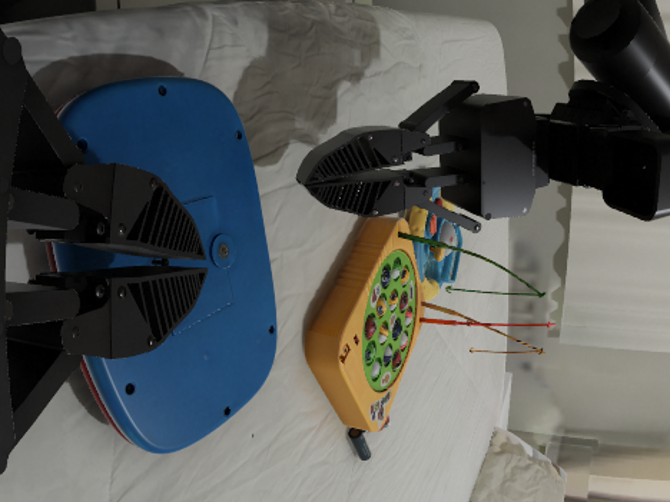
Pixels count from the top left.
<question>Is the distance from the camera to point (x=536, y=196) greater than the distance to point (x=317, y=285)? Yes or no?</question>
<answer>yes</answer>
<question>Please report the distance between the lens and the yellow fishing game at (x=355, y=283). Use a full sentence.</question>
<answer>As far as I can tell, the yellow fishing game at (x=355, y=283) is 15.7 inches from the camera.</answer>
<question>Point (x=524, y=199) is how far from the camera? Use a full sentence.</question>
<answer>In camera coordinates, point (x=524, y=199) has a depth of 12.2 inches.</answer>
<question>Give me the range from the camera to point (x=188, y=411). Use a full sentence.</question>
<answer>Along the camera's viewing axis, point (x=188, y=411) is 8.7 inches out.</answer>
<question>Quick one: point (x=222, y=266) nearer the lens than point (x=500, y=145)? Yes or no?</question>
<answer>yes</answer>
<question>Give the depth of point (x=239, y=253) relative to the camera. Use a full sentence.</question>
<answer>As far as I can tell, point (x=239, y=253) is 10.1 inches from the camera.</answer>
